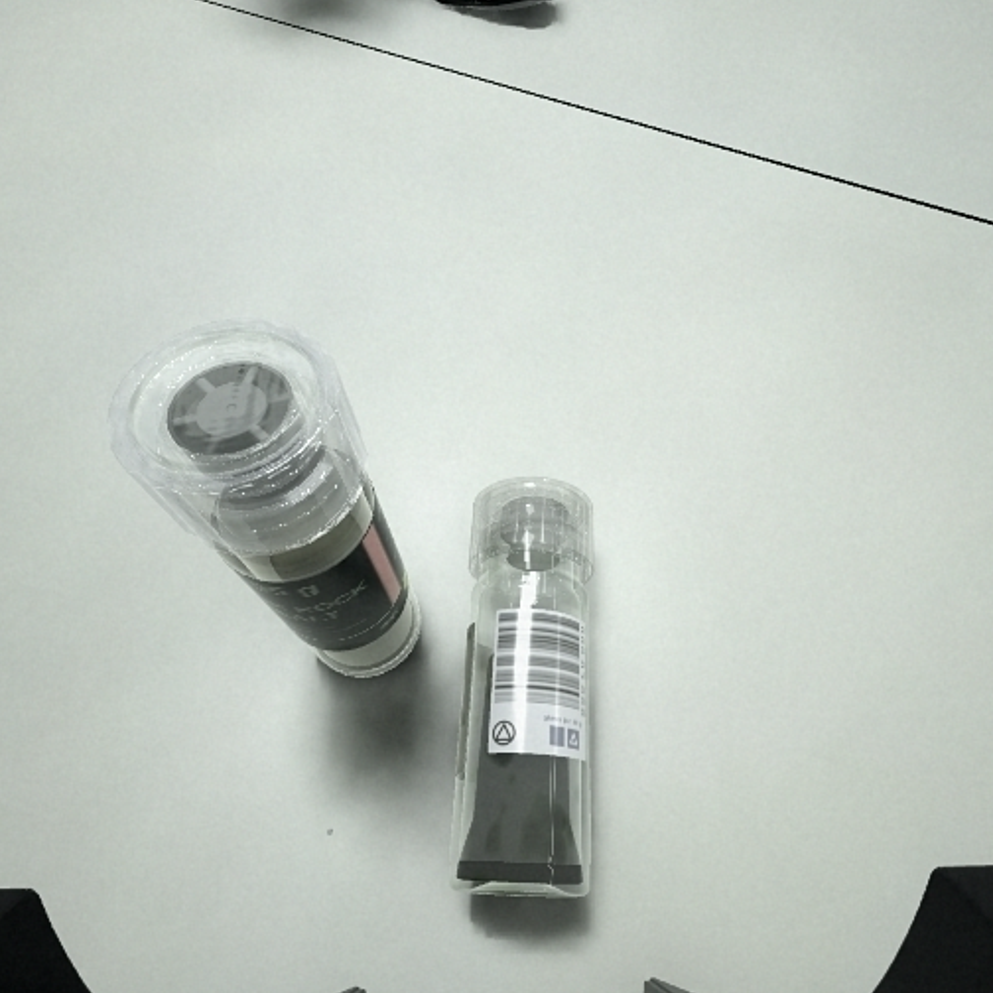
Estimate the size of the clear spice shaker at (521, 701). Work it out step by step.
True size ≈ 13.1 cm
Endpoints: (519, 896), (525, 476)
Apparent size = √((525 - 519)² + (896 - 476)²) = 420 px
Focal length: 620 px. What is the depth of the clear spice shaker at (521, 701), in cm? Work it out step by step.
Depth = focal length × true size / apparent size = 620 × 13.1 / 420 = 19.3 cm
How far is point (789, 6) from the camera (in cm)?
48.4
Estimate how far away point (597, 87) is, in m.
0.429
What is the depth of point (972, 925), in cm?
4.5
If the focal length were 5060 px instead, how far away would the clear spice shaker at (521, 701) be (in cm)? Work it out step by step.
Depth = focal length × true size / apparent size = 5060 × 13.1 / 420 = 157.8 cm
